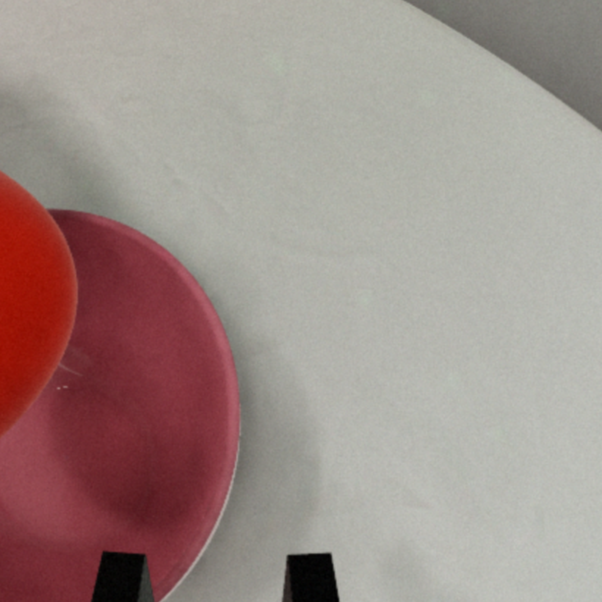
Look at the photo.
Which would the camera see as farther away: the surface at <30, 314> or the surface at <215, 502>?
surface at <215, 502>
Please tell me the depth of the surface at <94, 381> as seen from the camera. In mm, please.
212
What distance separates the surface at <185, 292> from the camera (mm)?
164
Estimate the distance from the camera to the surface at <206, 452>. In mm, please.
179
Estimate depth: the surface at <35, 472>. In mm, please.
194
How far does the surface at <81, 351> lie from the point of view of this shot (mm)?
211
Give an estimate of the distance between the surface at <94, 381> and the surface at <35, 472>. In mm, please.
45
